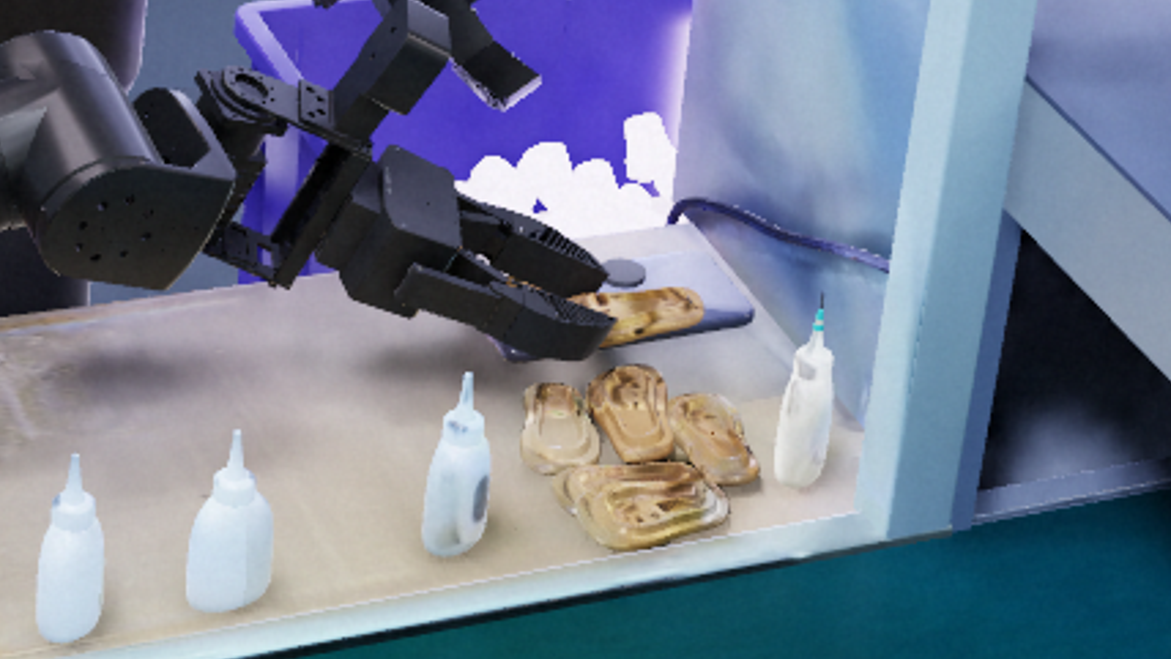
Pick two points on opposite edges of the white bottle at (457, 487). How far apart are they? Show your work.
Physical span ≈ 10.0 cm
Edge pixels: (449, 555), (472, 375)
Span in the image = sqrt((472 - 449)^2 + (555 - 375)^2) = 181 px
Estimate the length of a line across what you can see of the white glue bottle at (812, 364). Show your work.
Physical span ≈ 11.4 cm
Edge pixels: (795, 489), (823, 292)
Span in the image = sqrt((823 - 795)^2 + (489 - 292)^2) = 199 px
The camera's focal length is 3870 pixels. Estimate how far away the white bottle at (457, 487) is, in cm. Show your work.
Depth = focal length * physical span / span in the image = 3870 * 10.0 / 181 = 213.8 cm
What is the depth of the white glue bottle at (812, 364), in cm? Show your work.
Depth = focal length * physical span / span in the image = 3870 * 11.4 / 199 = 221.7 cm
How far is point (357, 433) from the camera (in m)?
2.126
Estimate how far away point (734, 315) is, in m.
2.261
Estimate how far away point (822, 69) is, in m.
2.183
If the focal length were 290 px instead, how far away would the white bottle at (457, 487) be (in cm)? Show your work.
Depth = focal length * physical span / span in the image = 290 * 10.0 / 181 = 16.0 cm
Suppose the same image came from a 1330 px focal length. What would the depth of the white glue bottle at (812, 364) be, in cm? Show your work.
Depth = focal length * physical span / span in the image = 1330 * 11.4 / 199 = 76.2 cm
